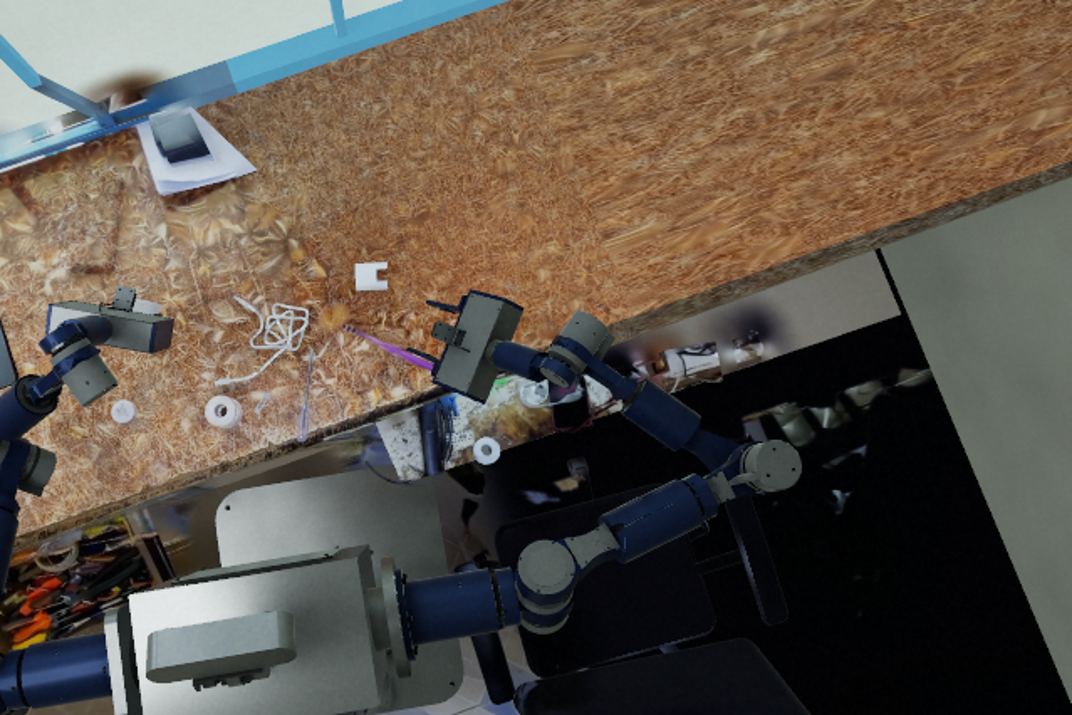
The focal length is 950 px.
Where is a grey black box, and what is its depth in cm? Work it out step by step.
Pixel: (176, 148)
Edge pixels: (172, 119), (193, 164)
Apparent span = sqrt((193 - 172)^2 + (164 - 119)^2) = 50 px
Real span: about 8.1 cm
Depth = focal length * real span / apparent span = 950 * 8.1 / 50 = 153.9 cm
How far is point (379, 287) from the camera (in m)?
1.590
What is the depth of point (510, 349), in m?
1.338
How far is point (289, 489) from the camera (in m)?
2.229
